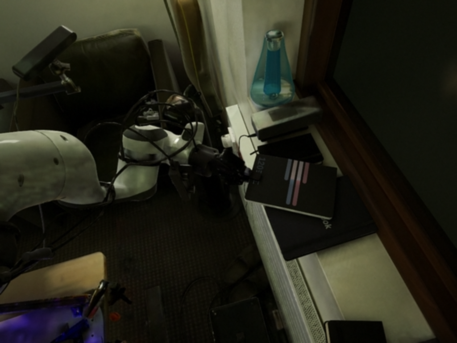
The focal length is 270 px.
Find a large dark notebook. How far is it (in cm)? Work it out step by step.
Position in the image: (290, 238)
Edges: (275, 236), (363, 202)
Size in pixels = √((363 - 275)² + (236 - 202)²) = 94 px
True size ≈ 21.1 cm
Depth = focal length × true size / size in pixels = 270 × 21.1 / 94 = 60.6 cm
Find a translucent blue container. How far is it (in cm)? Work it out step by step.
Position in the image: (265, 94)
Edges: (262, 46), (275, 106)
Size in pixels = √((275 - 262)² + (106 - 46)²) = 61 px
True size ≈ 15.1 cm
Depth = focal length × true size / size in pixels = 270 × 15.1 / 61 = 66.8 cm
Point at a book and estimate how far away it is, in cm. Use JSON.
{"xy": [284, 183], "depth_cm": 63.2}
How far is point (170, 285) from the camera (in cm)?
161.0
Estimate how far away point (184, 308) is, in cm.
153.7
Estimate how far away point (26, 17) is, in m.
1.45
